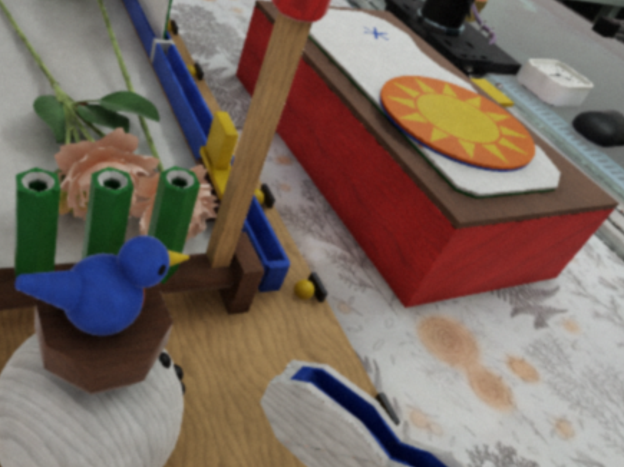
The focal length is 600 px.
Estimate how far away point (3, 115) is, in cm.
47.7
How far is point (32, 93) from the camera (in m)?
0.510
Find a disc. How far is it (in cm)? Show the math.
Pixel: (464, 136)
Opposite edges: (383, 86), (530, 160)
Apparent size = √((530 - 383)² + (160 - 86)²) = 165 px
Real size ≈ 12.7 cm
Depth = focal length × real size / apparent size = 600 × 12.7 / 165 = 46.2 cm
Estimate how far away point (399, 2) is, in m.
0.913
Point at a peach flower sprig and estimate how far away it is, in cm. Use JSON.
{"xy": [76, 182], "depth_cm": 39.2}
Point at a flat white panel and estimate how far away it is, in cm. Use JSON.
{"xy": [355, 56], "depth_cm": 54.1}
